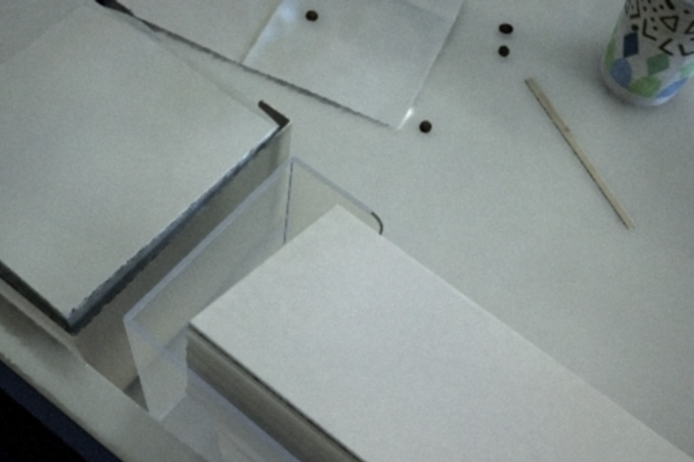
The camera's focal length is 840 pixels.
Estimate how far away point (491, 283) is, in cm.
53.8
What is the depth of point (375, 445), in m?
0.29
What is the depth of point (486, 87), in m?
0.61
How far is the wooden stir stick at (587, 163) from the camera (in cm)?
62.0
